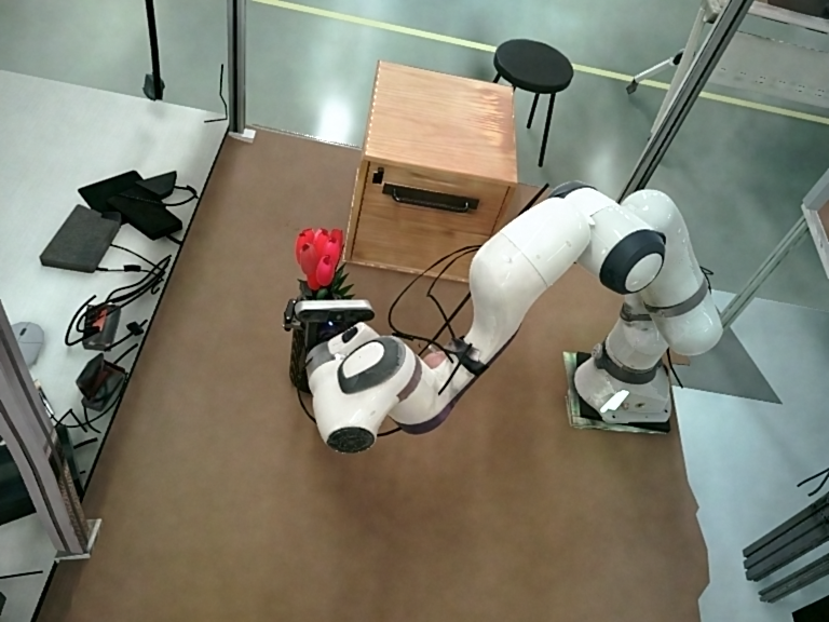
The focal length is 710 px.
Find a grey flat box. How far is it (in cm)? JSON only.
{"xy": [89, 237], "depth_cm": 158.9}
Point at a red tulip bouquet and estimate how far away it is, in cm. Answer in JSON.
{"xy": [322, 271], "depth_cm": 121.2}
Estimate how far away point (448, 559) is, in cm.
131.5
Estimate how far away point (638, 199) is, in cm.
113.1
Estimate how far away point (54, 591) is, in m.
1.152
